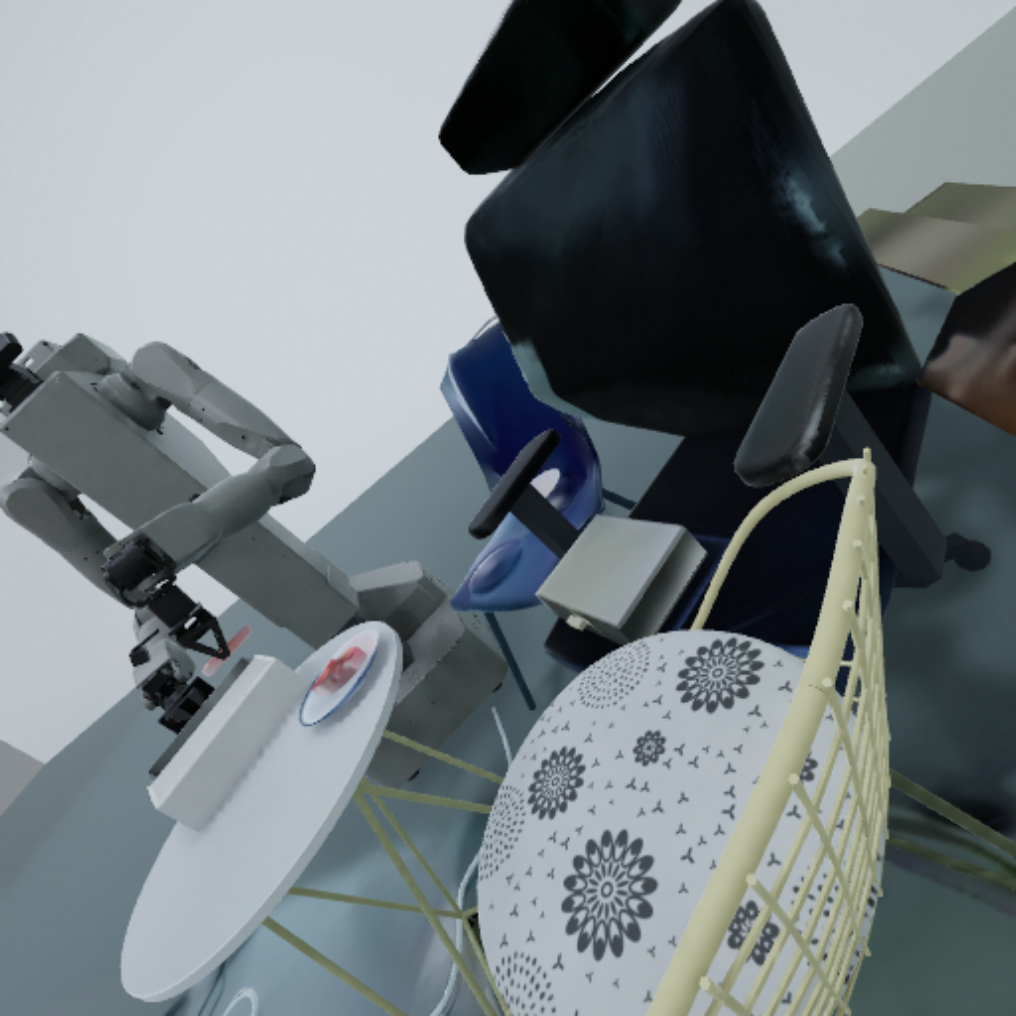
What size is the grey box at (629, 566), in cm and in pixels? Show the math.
True size ≈ 20.2 cm
Endpoints: (585, 628), (661, 522)
Size in pixels = √((661 − 585)² + (628 − 522)²) = 130 px
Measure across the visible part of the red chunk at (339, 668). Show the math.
True size ≈ 9.1 cm
Endpoints: (317, 696), (358, 647)
Size in pixels = √((358 − 317)² + (696 − 647)²) = 64 px
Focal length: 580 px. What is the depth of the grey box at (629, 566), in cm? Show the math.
Depth = focal length × true size / size in pixels = 580 × 20.2 / 130 = 90.1 cm
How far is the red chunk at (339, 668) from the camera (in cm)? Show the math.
Depth = focal length × true size / size in pixels = 580 × 9.1 / 64 = 82.5 cm
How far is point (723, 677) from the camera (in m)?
0.601
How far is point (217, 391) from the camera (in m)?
1.373
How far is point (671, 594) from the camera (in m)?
0.824
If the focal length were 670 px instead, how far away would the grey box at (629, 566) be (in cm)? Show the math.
Depth = focal length × true size / size in pixels = 670 × 20.2 / 130 = 104.1 cm
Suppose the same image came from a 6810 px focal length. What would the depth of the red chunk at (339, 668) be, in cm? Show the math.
Depth = focal length × true size / size in pixels = 6810 × 9.1 / 64 = 968.3 cm
